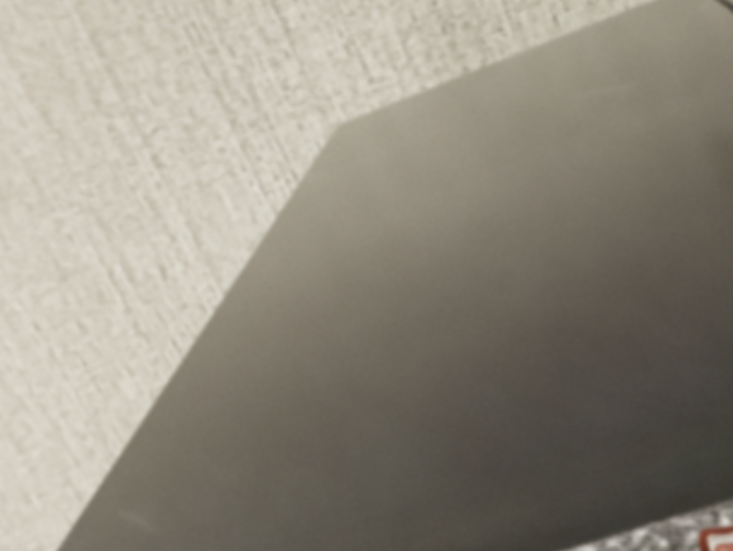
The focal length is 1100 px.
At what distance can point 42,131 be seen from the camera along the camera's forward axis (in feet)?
3.551

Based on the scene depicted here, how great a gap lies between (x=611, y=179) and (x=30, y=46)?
723 millimetres

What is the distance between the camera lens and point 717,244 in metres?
0.362

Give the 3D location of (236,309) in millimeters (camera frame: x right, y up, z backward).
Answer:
(-61, -17, -540)

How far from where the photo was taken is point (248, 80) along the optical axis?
1040 mm

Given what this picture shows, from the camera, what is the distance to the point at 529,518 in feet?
0.844

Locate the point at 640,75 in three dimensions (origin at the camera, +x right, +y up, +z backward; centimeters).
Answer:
(16.1, 11.7, -64.3)

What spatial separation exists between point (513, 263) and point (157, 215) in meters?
0.714

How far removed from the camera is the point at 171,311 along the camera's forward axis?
1130 millimetres

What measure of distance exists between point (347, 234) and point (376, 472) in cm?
28.1

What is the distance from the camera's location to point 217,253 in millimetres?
1103

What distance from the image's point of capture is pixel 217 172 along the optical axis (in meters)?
1.074

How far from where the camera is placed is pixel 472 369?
354 millimetres

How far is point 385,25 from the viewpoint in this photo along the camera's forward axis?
100.7 centimetres

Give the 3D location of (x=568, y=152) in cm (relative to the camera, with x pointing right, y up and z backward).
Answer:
(10.2, 6.2, -55.1)
